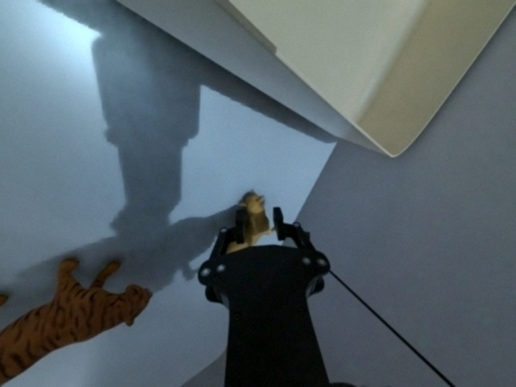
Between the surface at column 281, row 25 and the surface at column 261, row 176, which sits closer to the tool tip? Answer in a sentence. Closest is the surface at column 261, row 176.
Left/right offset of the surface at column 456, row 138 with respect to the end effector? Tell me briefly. About 20.0cm right, I think.
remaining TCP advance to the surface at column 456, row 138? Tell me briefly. About 2.0cm.
